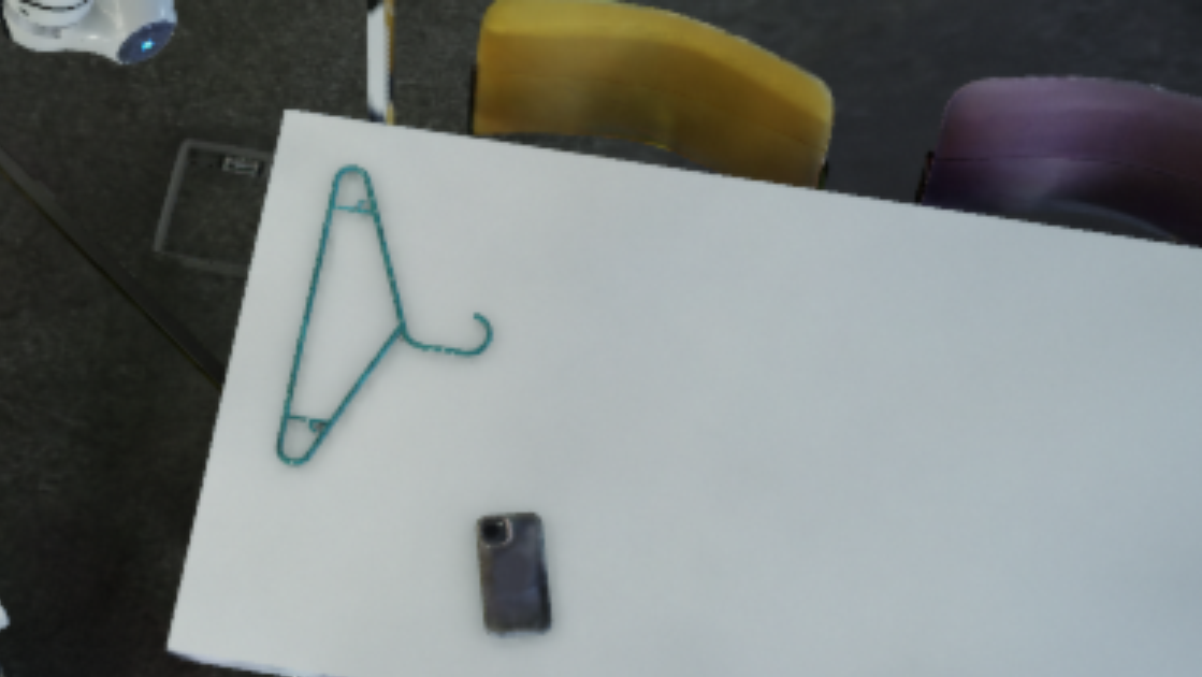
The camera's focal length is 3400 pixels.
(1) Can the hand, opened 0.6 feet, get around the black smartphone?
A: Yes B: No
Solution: A
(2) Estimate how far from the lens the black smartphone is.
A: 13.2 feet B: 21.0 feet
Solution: A
